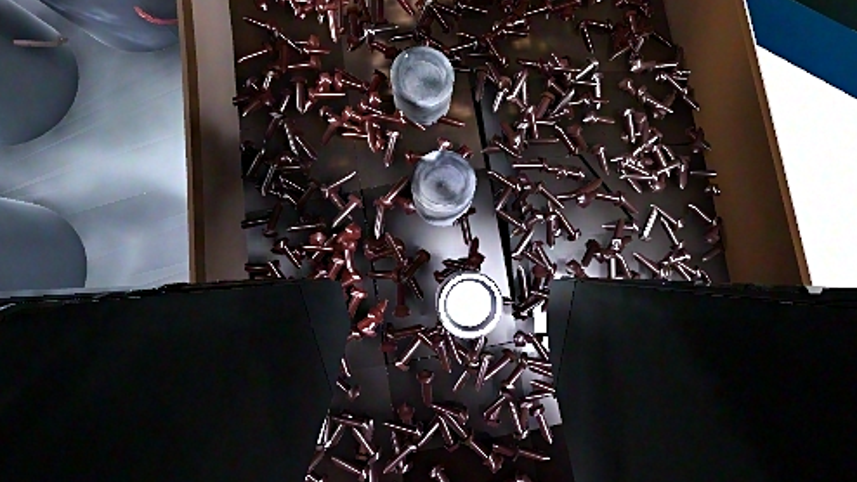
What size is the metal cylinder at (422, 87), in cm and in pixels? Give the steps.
Actual span ~ 2.3 cm
Endpoints: (422, 46), (422, 124)
Span in the image = 124 - 46 = 78 px
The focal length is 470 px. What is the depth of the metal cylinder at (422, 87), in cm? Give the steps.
Depth = focal length * actual span / span in the image = 470 * 2.3 / 78 = 13.9 cm
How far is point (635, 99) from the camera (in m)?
0.16
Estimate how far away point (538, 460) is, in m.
0.14
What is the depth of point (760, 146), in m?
0.14
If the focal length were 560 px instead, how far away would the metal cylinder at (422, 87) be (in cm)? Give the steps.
Depth = focal length * actual span / span in the image = 560 * 2.3 / 78 = 16.5 cm
